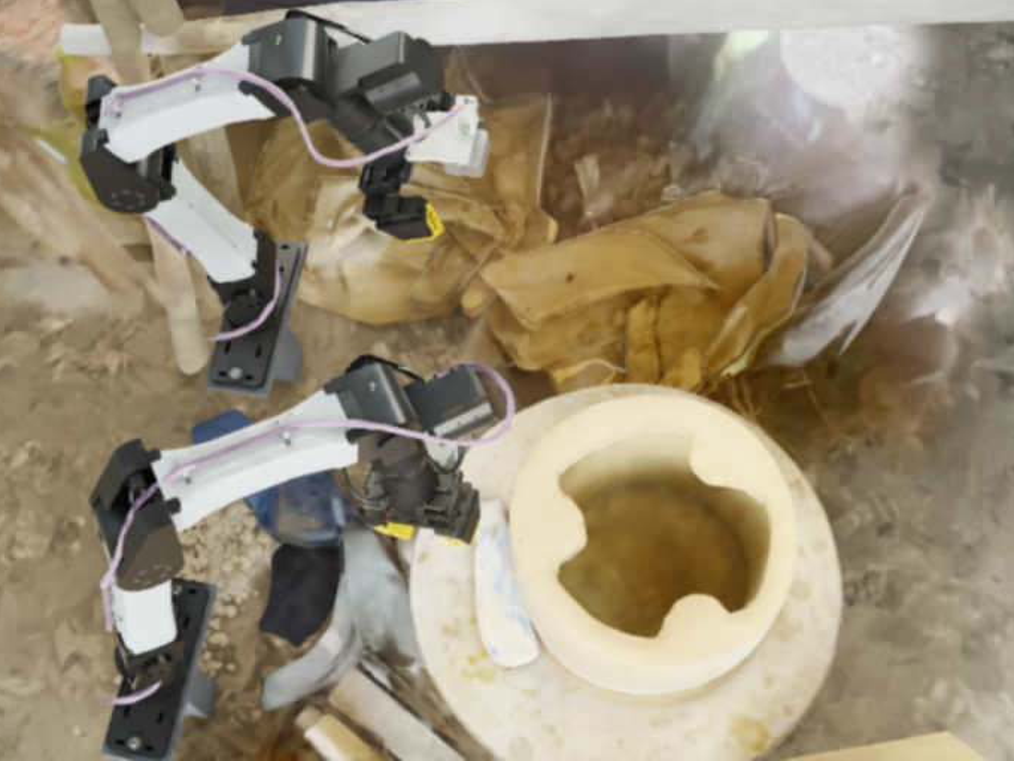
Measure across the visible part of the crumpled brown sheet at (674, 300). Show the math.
True size ≈ 38.4 cm
Edge pixels: (511, 355), (806, 257)
Size in the image = √((806 − 511)² + (355 − 257)²) = 311 px
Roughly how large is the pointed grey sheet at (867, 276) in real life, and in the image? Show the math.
True size ≈ 24.1 cm
Edge pixels: (781, 366), (921, 221)
Size in the image = √((921 − 781)² + (366 − 221)²) = 202 px
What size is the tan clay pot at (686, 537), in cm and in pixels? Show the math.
True size ≈ 29.4 cm
Edge pixels: (626, 396), (684, 689)
Size in the image = √((684 − 626)² + (689 − 396)²) = 299 px
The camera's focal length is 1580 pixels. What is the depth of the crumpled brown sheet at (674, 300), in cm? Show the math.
Distance = focal length × true size / size in the image = 1580 × 38.4 / 311 = 195.1 cm
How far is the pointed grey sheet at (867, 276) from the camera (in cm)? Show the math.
Distance = focal length × true size / size in the image = 1580 × 24.1 / 202 = 188.5 cm
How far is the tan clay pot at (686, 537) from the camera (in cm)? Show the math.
Distance = focal length × true size / size in the image = 1580 × 29.4 / 299 = 155.4 cm
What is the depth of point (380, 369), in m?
1.459
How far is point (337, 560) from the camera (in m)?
1.974
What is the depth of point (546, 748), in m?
1.668
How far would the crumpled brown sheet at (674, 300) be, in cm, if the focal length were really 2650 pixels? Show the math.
Distance = focal length × true size / size in the image = 2650 × 38.4 / 311 = 327.2 cm
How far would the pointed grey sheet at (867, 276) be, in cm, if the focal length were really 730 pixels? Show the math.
Distance = focal length × true size / size in the image = 730 × 24.1 / 202 = 87.1 cm
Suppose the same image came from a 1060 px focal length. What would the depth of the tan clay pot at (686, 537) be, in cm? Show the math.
Distance = focal length × true size / size in the image = 1060 × 29.4 / 299 = 104.2 cm
